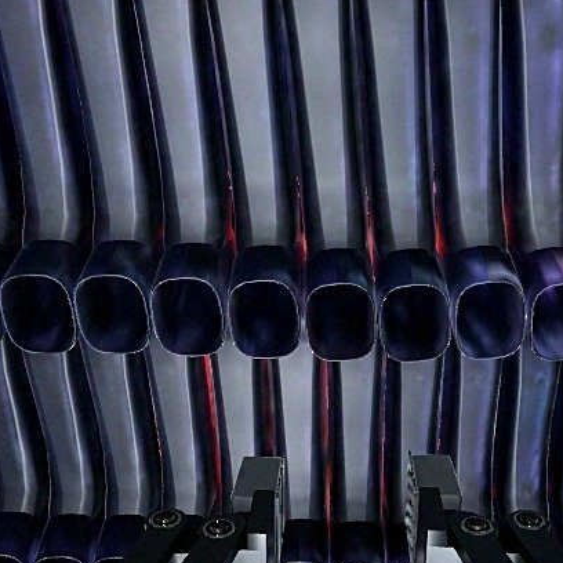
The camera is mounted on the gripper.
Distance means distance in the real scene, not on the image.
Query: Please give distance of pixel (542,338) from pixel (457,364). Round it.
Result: 5 cm.
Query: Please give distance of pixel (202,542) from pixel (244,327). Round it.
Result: 15 cm.
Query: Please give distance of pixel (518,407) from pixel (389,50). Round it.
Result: 16 cm.
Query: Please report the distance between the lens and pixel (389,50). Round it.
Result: 25 cm.
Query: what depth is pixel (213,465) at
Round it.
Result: 37 cm.
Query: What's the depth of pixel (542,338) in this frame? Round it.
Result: 28 cm.
